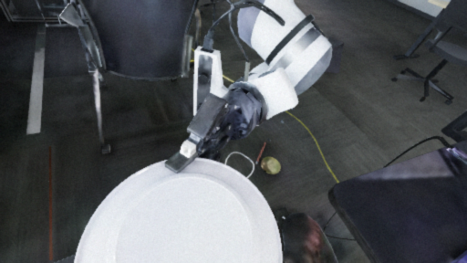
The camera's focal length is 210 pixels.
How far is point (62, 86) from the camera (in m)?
1.404
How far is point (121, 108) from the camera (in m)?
1.379
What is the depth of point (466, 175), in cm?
40.7
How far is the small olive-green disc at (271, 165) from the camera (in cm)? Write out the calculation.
Actual size ≈ 12.7 cm
Edge pixels: (260, 165), (280, 165)
Apparent size = 280 − 260 = 20 px
Depth = focal length × actual size / apparent size = 210 × 12.7 / 20 = 133.3 cm
